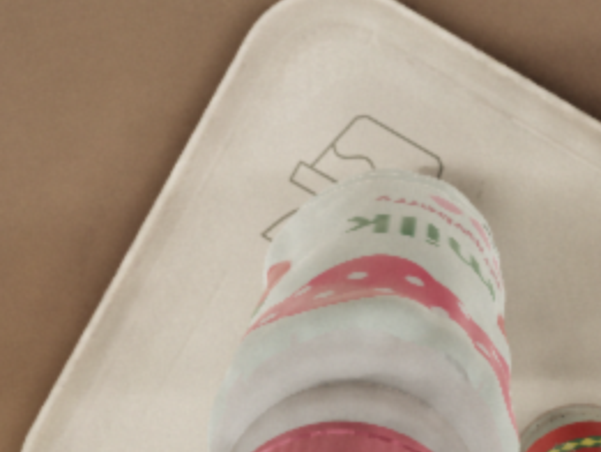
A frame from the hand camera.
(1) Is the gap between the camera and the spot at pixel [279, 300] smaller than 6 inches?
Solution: nope
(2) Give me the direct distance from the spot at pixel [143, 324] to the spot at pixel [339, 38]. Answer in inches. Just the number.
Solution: 4.6
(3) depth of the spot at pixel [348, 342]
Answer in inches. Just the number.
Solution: 6.9
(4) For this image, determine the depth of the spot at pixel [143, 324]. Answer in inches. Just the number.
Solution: 14.6
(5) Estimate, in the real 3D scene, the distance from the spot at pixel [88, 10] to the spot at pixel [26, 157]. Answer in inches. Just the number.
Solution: 2.1
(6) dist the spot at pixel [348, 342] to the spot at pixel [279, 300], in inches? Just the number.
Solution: 1.7
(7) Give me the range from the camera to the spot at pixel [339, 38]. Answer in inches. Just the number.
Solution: 13.6
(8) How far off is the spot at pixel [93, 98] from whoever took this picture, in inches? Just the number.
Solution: 14.3
